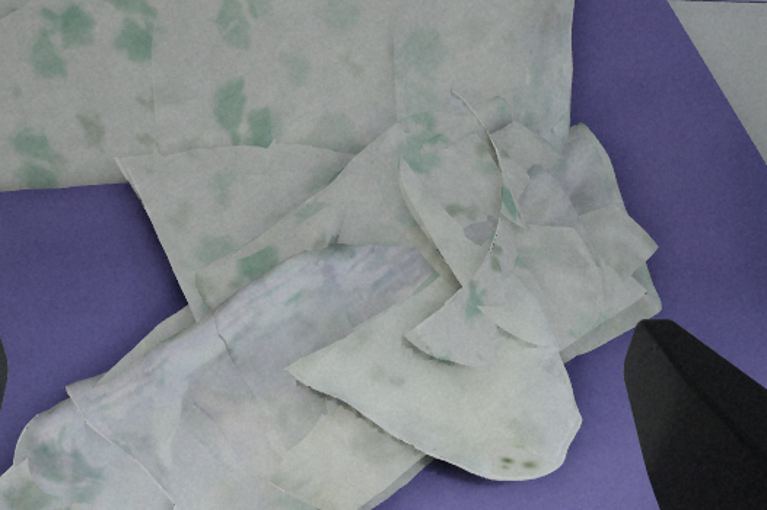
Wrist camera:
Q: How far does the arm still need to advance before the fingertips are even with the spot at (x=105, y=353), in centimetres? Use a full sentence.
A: Measured along the approach axis, the fingertips are short of the spot at (x=105, y=353) by 8.9 cm.
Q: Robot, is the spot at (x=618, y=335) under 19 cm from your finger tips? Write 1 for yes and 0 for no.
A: 1
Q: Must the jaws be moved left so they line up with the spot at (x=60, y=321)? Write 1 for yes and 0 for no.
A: 1
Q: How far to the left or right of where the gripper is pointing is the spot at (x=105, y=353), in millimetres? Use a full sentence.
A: To line the gripper up with the spot at (x=105, y=353), it needs to move 59 mm to the left.
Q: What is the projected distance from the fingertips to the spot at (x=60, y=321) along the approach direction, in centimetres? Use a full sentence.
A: In the pointing direction, the distance still to close between the jaws and the spot at (x=60, y=321) is 9.5 cm.
